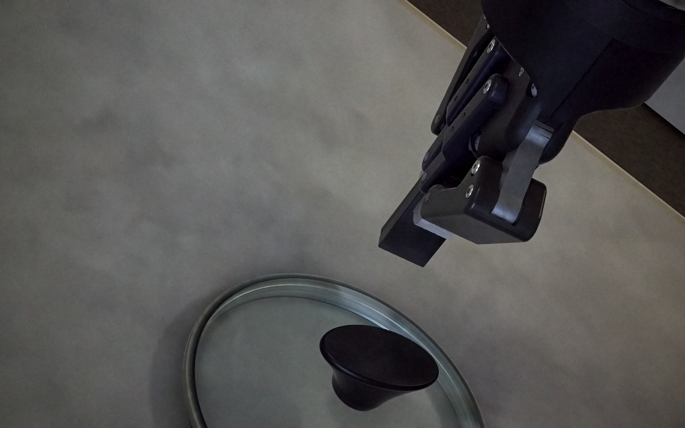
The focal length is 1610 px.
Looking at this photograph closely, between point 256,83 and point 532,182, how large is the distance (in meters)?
0.402

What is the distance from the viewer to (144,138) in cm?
88.1

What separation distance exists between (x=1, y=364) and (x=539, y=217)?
0.290 m

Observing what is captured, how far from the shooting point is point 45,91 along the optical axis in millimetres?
870

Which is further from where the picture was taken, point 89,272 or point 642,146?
point 642,146

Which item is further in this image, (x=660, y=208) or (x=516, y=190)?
(x=660, y=208)

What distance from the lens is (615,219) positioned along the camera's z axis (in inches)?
40.54

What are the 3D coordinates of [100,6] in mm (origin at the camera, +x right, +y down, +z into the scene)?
(-141, -121, 938)

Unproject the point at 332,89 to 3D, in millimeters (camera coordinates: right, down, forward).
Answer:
(-6, -77, 986)

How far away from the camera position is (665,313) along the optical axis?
3.246 ft

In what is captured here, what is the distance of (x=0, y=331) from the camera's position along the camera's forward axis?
75.2cm

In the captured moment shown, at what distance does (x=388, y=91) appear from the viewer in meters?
1.010

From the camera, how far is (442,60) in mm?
1059

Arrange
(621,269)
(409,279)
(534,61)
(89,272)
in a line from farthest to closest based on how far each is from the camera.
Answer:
(621,269), (409,279), (89,272), (534,61)

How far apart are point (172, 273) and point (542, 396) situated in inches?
8.65

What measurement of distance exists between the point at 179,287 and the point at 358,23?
0.954ft

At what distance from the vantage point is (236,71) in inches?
37.59

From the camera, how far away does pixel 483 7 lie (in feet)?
1.877

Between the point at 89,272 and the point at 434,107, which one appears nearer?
the point at 89,272

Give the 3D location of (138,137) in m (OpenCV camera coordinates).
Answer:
(-0.112, -0.042, 0.880)

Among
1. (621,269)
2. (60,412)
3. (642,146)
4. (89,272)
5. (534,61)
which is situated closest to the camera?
(534,61)

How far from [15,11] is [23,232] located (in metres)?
0.163

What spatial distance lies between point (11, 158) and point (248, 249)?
13.3 cm
